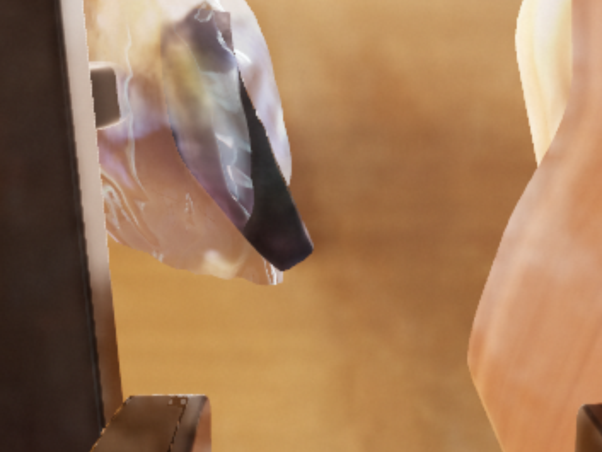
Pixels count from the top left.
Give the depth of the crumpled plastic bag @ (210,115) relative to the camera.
40.4 cm.
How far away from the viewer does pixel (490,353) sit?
14.7 cm.
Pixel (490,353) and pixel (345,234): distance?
32.3 cm.
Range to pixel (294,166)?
46.3 cm.
